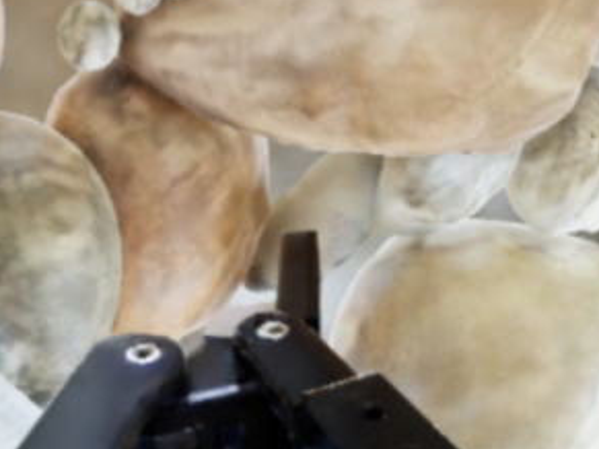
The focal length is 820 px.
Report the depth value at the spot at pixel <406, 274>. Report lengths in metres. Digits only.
0.214
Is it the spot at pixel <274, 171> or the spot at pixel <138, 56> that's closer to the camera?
spot at pixel <138, 56>
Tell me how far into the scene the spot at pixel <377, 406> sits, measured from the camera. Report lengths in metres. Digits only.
0.096
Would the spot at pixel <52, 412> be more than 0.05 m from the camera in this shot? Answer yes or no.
Yes.
